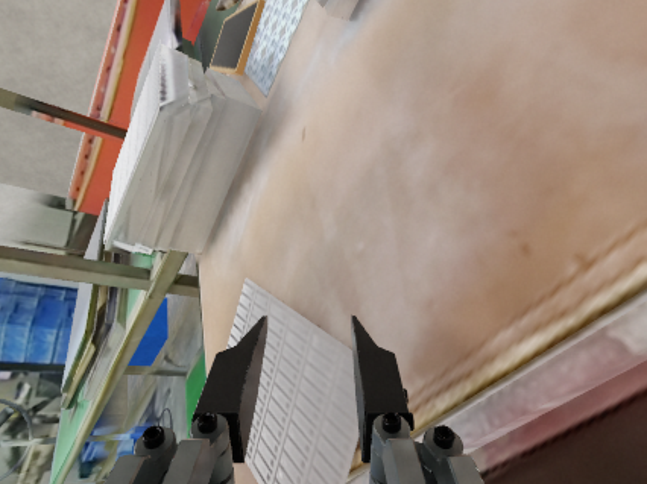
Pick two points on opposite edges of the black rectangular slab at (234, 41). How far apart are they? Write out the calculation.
True span ≈ 9.1 cm
Edge pixels: (225, 72), (246, 4)
Span in pixels = √((246 - 225)² + (72 - 4)²) = 71 px
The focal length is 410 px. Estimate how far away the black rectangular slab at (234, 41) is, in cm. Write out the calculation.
Depth = focal length × true span / span in pixels = 410 × 9.1 / 71 = 52.5 cm
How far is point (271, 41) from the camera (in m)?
0.452
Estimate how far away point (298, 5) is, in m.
0.410
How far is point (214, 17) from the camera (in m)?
0.976
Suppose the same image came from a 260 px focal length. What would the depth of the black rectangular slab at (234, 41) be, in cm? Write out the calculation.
Depth = focal length × true span / span in pixels = 260 × 9.1 / 71 = 33.3 cm
